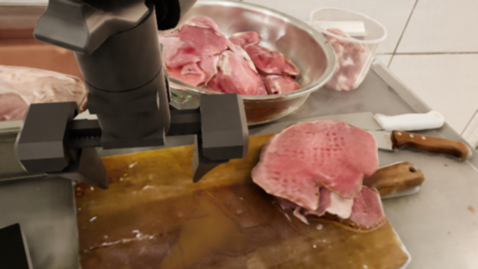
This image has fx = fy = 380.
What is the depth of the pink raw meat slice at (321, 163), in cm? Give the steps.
Physical size ≈ 12.4 cm
Opposite edges: (269, 141), (362, 180)
Size in pixels = sqrt((362 - 269)^2 + (180 - 141)^2) = 101 px
Depth = focal length * physical size / size in pixels = 380 * 12.4 / 101 = 46.7 cm
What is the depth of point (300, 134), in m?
0.502
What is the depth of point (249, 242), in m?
0.414
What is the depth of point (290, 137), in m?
0.497
